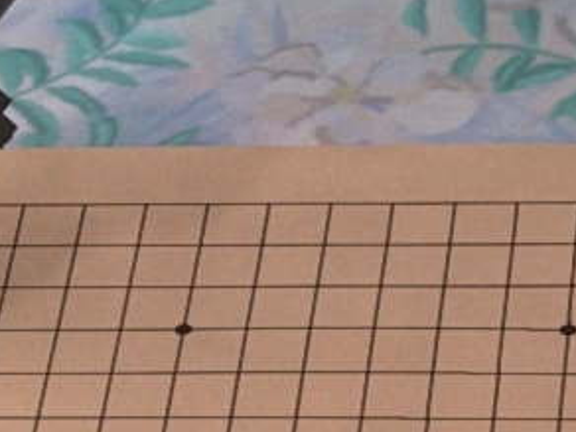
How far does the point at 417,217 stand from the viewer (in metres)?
1.81

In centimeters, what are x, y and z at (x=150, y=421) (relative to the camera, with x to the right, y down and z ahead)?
(-4.7, 7.0, 174.0)

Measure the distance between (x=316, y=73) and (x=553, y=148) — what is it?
0.340ft

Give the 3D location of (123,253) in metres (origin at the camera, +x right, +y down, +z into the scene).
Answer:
(-0.059, 0.013, 1.814)

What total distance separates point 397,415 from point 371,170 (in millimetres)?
136

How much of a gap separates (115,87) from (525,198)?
0.17m

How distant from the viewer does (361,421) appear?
1731mm

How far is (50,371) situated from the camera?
1.77 meters

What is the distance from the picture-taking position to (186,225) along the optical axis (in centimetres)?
182.3

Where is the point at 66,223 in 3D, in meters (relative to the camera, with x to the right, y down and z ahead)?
(-0.080, 0.003, 1.830)

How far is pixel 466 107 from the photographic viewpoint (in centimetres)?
186.6

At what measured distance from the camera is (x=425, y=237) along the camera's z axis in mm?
1805

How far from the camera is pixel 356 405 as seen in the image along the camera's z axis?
5.700 feet

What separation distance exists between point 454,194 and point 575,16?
0.348 feet

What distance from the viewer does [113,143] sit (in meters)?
1.87

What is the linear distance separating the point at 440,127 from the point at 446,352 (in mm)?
130

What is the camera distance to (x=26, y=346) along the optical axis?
177.8cm

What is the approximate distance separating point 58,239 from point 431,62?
0.538 ft
